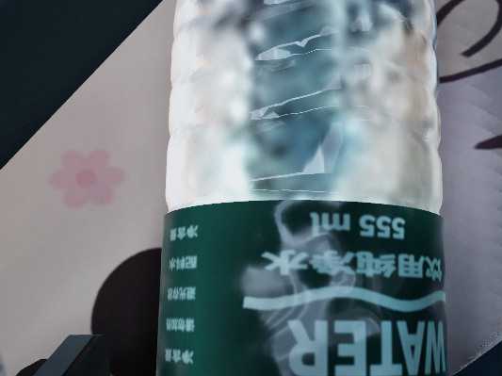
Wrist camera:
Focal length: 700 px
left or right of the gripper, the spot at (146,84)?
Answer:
Left.
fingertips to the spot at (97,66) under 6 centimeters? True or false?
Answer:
False.
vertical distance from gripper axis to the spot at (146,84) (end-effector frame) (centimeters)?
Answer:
Up 5.8 centimeters.
